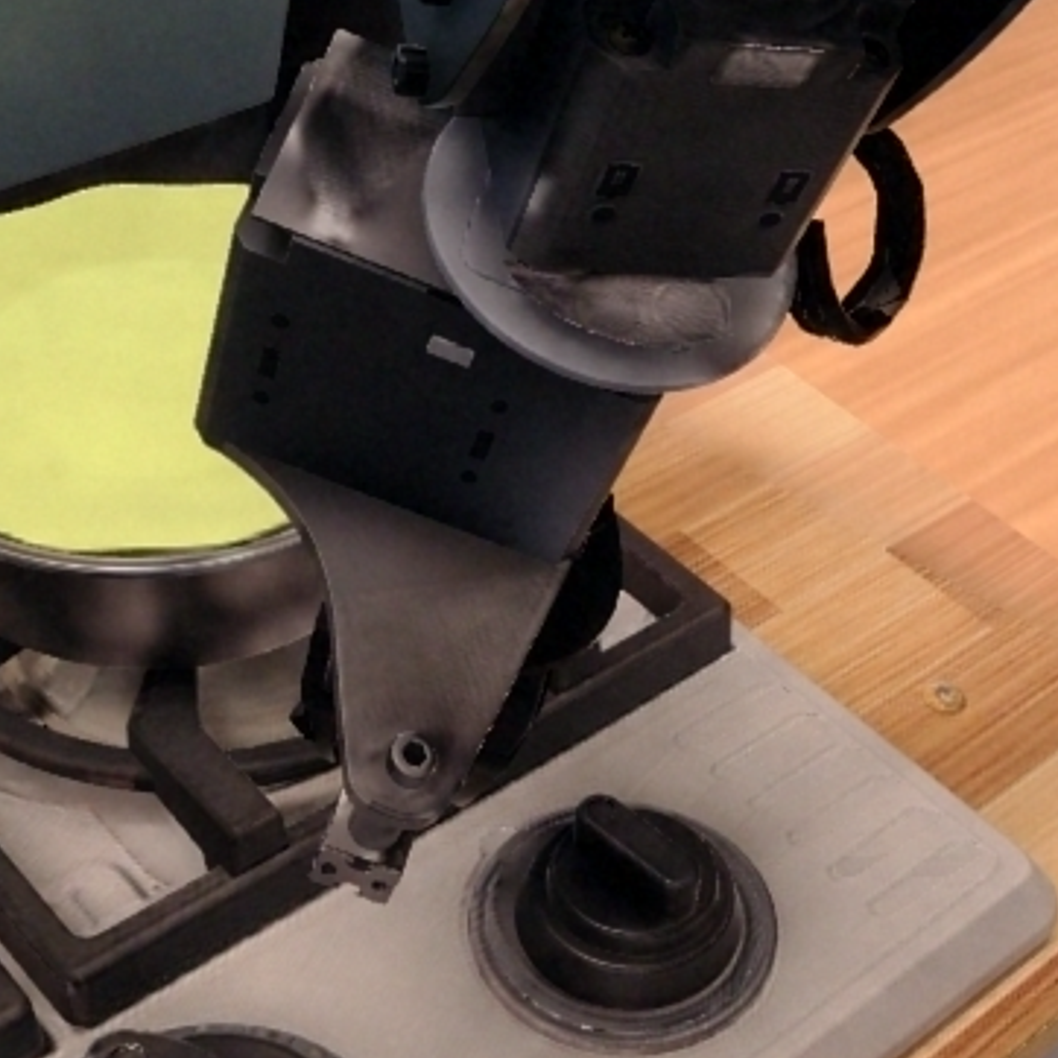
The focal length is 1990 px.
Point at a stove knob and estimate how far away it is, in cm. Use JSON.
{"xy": [583, 910], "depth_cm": 30.3}
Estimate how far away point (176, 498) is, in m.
0.310
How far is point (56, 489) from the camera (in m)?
0.309
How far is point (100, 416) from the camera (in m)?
0.321
